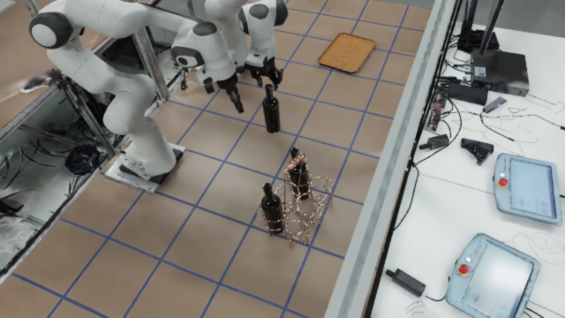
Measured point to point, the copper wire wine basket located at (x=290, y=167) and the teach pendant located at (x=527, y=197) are 3.2 ft apart.
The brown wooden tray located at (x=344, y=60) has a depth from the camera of 6.8 ft.
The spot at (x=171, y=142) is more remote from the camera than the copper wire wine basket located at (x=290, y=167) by 1.8 ft.
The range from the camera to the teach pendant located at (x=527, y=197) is 5.1 ft.
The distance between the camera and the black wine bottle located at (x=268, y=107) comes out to 5.4 ft.
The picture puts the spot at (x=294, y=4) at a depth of 8.1 ft.
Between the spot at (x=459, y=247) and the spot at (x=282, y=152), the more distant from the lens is the spot at (x=282, y=152).
